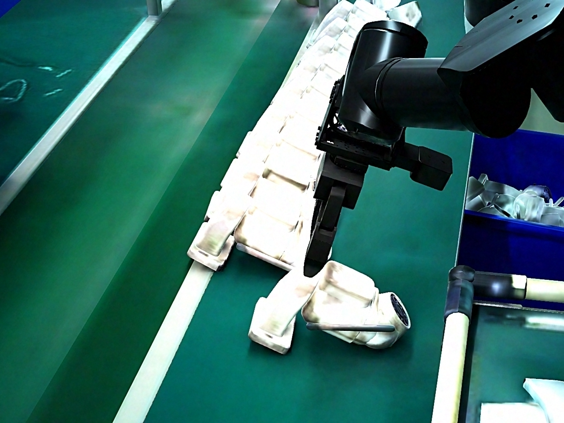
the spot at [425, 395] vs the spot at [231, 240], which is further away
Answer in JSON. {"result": "spot at [231, 240]"}
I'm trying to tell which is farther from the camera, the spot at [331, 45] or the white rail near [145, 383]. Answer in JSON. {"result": "spot at [331, 45]"}
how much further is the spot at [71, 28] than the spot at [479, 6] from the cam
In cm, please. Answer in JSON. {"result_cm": 111}
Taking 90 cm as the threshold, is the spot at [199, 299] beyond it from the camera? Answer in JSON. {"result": true}
